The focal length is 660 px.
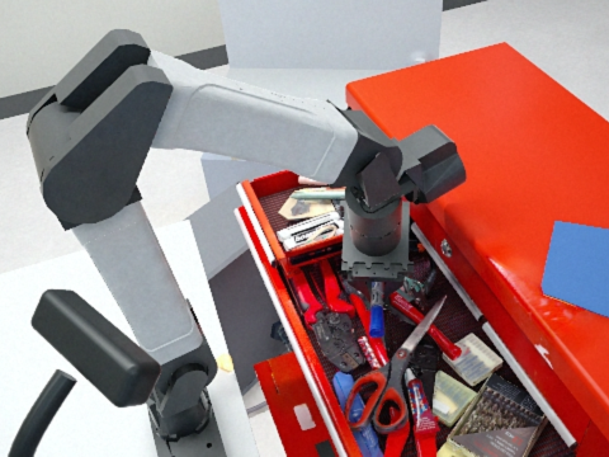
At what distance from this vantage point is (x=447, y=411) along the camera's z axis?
713 millimetres

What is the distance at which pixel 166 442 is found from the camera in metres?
0.72

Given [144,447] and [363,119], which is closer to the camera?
[363,119]

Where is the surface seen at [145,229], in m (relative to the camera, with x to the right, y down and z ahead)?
(-0.130, 0.001, 0.534)

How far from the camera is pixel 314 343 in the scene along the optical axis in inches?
31.81

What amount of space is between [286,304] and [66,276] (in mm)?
338

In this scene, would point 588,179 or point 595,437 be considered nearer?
point 595,437

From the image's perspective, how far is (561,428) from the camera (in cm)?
62.0

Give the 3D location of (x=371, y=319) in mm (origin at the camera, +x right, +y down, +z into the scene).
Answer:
(80, 108, 782)

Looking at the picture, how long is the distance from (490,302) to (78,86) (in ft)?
1.51

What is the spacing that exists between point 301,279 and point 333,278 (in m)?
0.04

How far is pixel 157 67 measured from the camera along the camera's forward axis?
1.553 ft

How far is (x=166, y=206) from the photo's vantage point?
242.0cm

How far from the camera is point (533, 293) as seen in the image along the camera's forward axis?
0.63 metres

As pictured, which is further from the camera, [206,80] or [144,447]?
[144,447]

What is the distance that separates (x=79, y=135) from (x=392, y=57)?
1644 mm

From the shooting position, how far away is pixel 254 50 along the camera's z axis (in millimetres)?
2025
